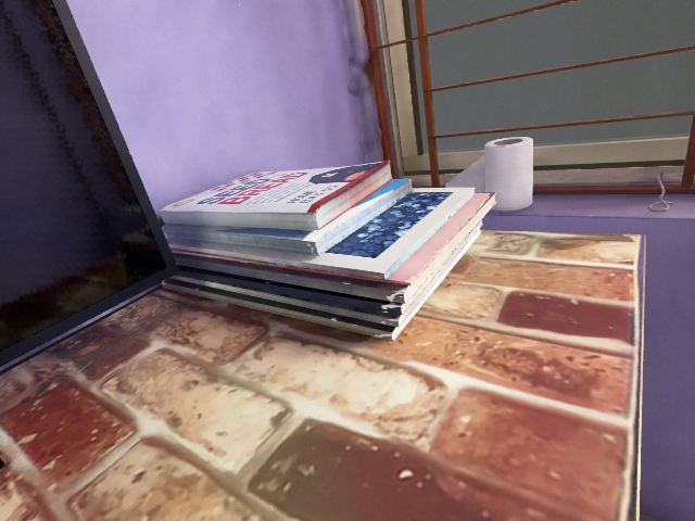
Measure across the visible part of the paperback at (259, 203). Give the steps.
Physical span ≈ 23.9 cm
Edge pixels: (159, 212), (372, 193)
Span in the image = √((372 − 159)² + (212 − 193)²) = 214 px
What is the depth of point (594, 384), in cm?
21.4
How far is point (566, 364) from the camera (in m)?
0.23
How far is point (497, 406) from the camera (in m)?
0.21
